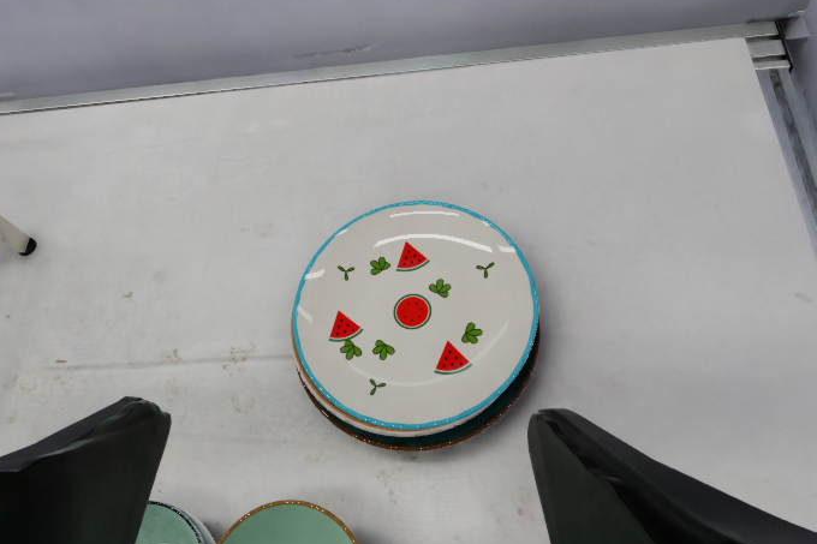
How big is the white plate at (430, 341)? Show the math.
True size ≈ 20.7 cm
Opposite edges: (293, 315), (537, 315)
Size in pixels = 537 - 293 = 244 px
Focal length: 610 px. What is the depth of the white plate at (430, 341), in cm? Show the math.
Depth = focal length × true size / size in pixels = 610 × 20.7 / 244 = 51.8 cm
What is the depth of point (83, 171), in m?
0.748
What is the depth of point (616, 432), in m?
0.490
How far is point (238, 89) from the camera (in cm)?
78.6
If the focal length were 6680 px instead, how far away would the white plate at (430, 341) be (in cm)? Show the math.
Depth = focal length × true size / size in pixels = 6680 × 20.7 / 244 = 566.7 cm
